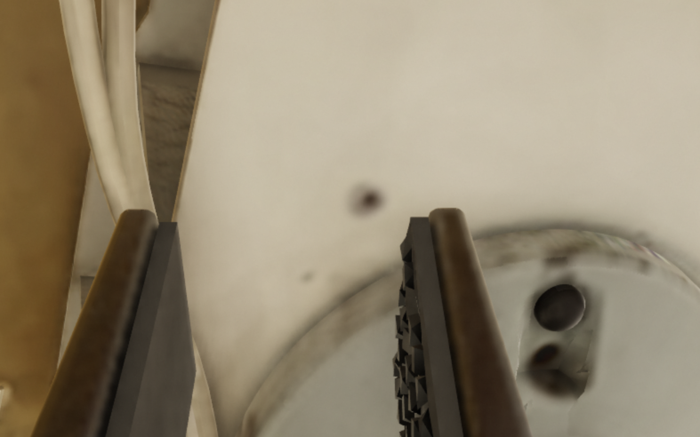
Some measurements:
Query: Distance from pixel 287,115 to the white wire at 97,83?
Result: 1.2 inches.
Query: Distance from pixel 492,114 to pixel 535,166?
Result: 0.6 inches.
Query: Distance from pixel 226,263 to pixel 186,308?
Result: 1.8 inches.
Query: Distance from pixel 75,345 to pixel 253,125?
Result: 2.5 inches.
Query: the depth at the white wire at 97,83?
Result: 4.7 inches.
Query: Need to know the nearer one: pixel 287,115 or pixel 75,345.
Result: Pixel 75,345.
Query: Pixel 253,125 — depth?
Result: 5.3 inches.
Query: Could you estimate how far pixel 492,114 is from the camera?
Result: 5.8 inches.
